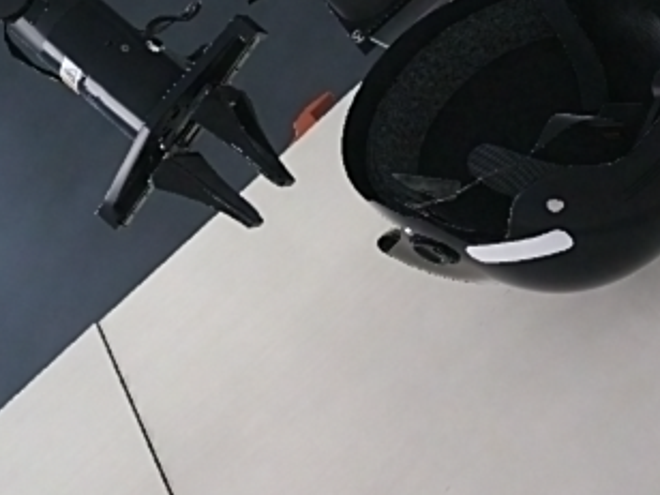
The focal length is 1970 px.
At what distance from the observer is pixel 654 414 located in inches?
47.38

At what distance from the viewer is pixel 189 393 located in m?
1.497

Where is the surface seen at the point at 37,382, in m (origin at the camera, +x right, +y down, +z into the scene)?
(-0.240, 0.111, 1.624)

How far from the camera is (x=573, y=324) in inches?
50.68

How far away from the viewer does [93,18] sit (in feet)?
4.224

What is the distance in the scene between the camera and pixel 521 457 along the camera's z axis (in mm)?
1252

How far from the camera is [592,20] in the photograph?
1.294 metres

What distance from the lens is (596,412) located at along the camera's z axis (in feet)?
4.047

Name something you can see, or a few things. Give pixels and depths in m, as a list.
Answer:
- black helmet [551,86]: 1.338 m

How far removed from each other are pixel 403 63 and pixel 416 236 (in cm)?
17.4

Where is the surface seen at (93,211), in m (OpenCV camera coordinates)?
(-0.376, -0.058, 3.141)

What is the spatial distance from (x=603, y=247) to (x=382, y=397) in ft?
0.805

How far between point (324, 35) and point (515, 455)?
5.942 ft

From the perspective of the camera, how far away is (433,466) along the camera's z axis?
4.253ft
